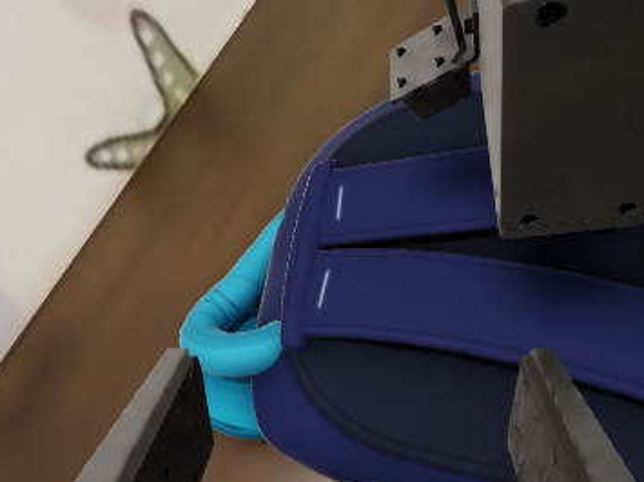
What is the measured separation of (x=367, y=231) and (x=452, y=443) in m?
0.11

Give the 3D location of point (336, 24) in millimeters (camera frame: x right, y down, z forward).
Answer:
(14, -171, 452)

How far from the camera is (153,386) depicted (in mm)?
95

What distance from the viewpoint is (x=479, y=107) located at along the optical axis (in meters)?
0.30

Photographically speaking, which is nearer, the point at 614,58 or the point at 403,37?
the point at 614,58

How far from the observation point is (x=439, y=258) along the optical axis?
25.1 cm

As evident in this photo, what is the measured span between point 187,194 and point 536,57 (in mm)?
330

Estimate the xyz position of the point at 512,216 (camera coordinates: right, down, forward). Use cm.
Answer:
(5.6, -0.7, 15.3)

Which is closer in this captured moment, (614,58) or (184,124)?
(614,58)

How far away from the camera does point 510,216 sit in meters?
0.15

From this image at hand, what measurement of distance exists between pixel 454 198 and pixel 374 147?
6.6 cm

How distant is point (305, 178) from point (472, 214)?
10.8cm

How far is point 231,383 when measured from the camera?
0.29 metres

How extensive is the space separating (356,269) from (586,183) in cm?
14.0

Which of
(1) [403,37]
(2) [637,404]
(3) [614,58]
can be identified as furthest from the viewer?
(1) [403,37]

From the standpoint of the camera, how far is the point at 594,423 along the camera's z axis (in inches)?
3.14

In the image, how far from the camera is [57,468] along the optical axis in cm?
32.5

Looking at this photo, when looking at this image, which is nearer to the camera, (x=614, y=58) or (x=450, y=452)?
(x=614, y=58)

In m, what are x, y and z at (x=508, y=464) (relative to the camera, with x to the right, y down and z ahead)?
(0.077, 0.092, 0.206)

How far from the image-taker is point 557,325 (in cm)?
21.5

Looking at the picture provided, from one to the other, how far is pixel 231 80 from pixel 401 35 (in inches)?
5.47

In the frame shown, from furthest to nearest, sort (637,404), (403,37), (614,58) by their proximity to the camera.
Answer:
(403,37), (637,404), (614,58)

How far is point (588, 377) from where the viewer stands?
202 millimetres
